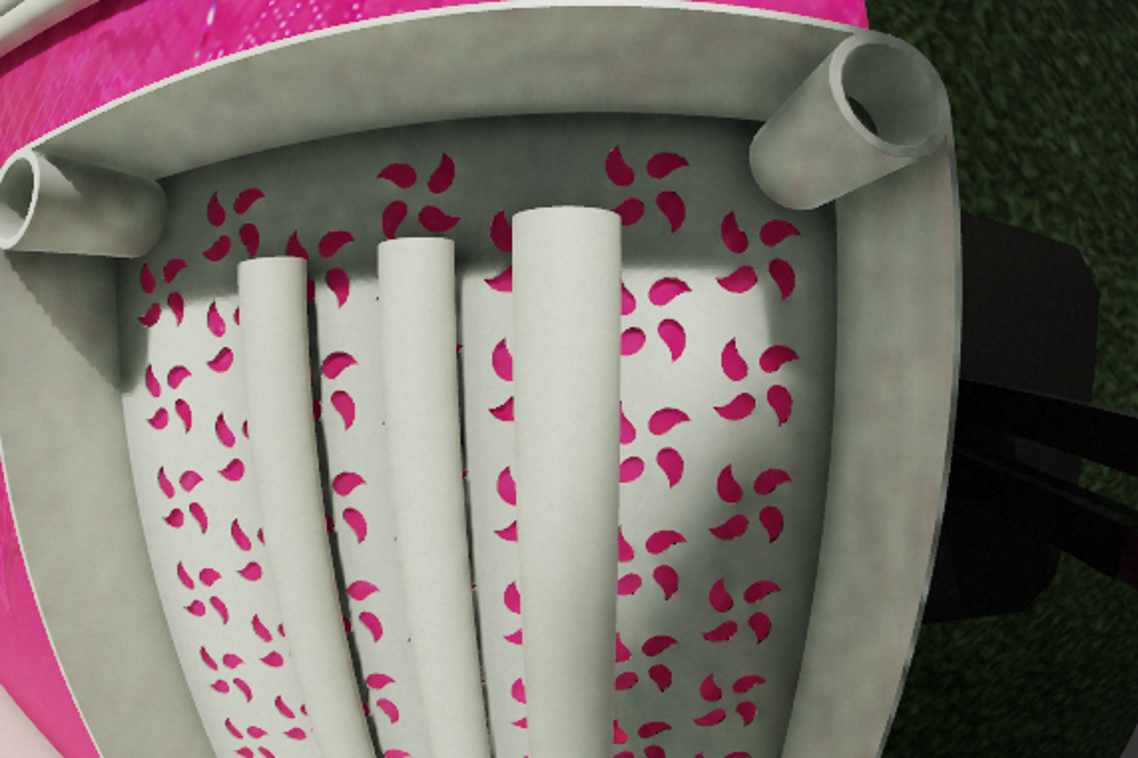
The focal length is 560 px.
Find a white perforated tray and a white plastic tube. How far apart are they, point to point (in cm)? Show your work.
White perforated tray: pixel (842, 150), depth ≈ 8.3 cm
White plastic tube: pixel (561, 477), depth ≈ 8.6 cm
Difference in the image plane ≈ 7.5 cm
Depth difference = 8.6 - 8.3 = 0.3 cm
Straight-line distance = sqrt(difference in the image plane^2 + depth difference^2) = sqrt(7.5^2 + 0.3^2) = 7.5 cm
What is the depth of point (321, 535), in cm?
13.3
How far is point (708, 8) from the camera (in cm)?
7.1
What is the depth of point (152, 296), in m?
0.129
